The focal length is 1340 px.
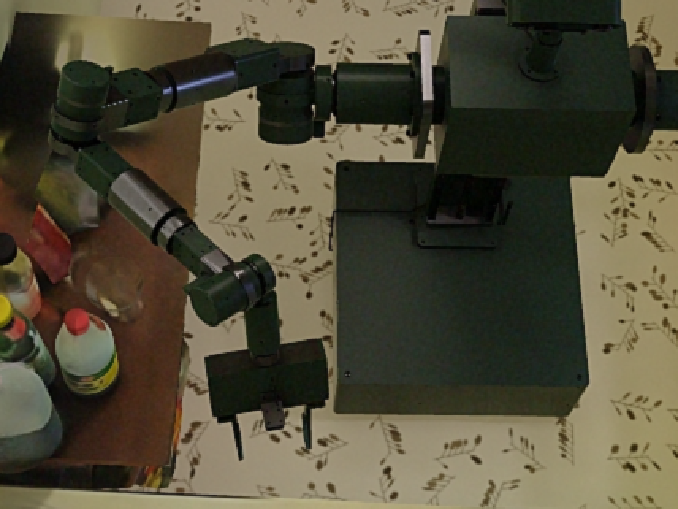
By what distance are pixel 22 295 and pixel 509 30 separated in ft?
2.733

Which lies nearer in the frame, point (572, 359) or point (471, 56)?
point (471, 56)

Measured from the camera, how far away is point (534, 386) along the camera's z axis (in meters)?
2.719

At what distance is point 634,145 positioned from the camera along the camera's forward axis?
6.702 feet

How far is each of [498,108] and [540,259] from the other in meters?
0.953

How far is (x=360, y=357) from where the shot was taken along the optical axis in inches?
107.32

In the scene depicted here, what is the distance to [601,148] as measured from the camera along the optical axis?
204.0cm

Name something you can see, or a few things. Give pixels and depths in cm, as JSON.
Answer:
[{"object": "white jug", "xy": [13, 436], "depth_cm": 190.7}, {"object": "glass", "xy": [113, 273], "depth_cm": 215.8}, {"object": "white bottle", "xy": [79, 357], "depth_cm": 194.3}, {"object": "red packet", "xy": [40, 238], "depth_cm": 212.6}]

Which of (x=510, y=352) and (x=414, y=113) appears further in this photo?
(x=510, y=352)

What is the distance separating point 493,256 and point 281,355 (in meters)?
1.182

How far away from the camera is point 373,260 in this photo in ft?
9.249

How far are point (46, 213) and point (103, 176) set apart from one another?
0.459 metres

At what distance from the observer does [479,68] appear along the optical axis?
1.961 meters

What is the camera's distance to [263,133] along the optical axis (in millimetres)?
2038

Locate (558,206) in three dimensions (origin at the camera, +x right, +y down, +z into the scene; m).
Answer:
(0.472, -0.102, 2.896)

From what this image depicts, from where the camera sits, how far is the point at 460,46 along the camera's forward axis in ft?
6.483

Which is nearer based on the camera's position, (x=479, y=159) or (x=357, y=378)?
(x=479, y=159)

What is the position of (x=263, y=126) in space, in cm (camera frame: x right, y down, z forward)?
(-11.4, -19.4, 203.2)
